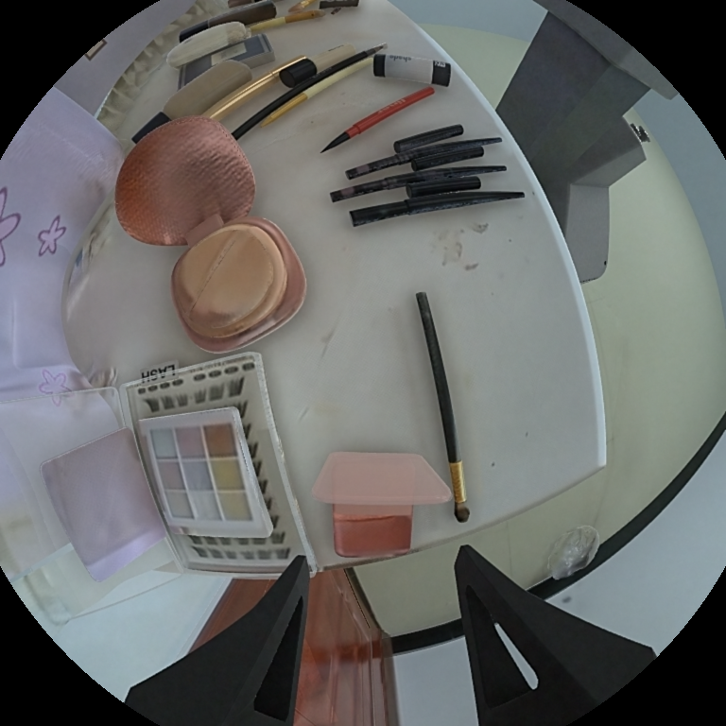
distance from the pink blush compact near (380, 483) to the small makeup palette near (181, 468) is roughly 4.6 in
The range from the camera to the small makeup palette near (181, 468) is 5.2 in.
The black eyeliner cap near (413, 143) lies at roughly 5.6 in from the camera.
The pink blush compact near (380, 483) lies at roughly 3.6 in from the camera.
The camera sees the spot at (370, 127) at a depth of 5.8 in.
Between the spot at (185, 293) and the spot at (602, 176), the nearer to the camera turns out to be the spot at (185, 293).
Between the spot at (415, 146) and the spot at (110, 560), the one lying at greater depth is the spot at (415, 146).
